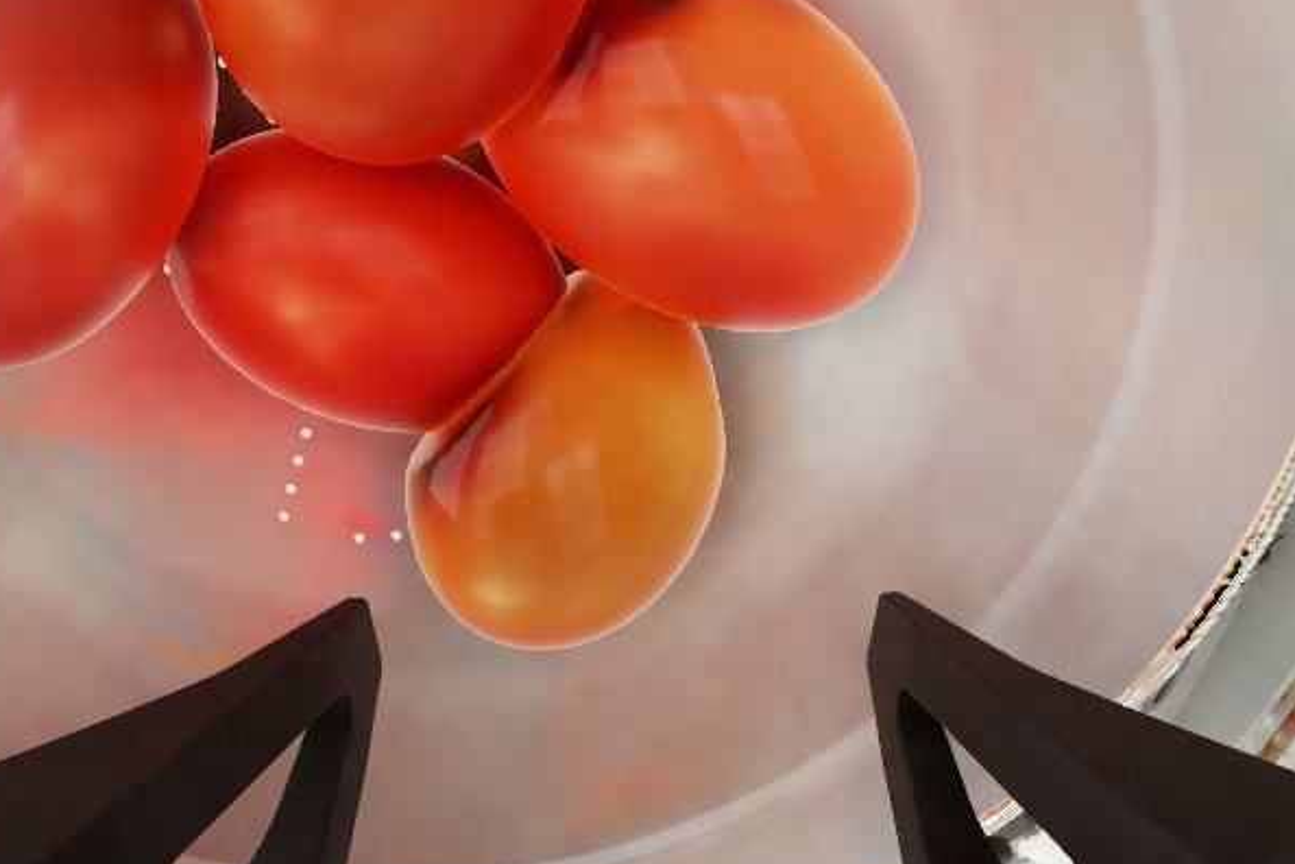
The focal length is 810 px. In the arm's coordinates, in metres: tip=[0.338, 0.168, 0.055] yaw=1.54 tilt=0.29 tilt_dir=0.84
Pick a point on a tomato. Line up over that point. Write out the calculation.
Tomato: at (713, 171)
Going straight down, the gripper lands at: (588, 516)
Gap right in the picture ~ 0.017 m
Gap up in the picture ~ 0.060 m
Picture right, in the arm's axes = (cos(yaw), sin(yaw)) = (cos(1.54), sin(1.54)) = (0.031, 1.000)
Picture up, in the arm's axes = (-sin(yaw), cos(yaw)) = (-1.000, 0.031)
Move = gap right * picture right + gap up * picture up = 0.017 * (0.031, 1.000) + 0.060 * (-1.000, 0.031) = (-0.059, 0.019) m
Goal = tip + move = (0.338, 0.168) + (-0.059, 0.019) = (0.279, 0.187) m
Length of the move = sqrt((-0.059)**2 + 0.019**2) = 0.062 m
Lined up before moving (within 0.02 m)? 0.062 >= 0.02, so no
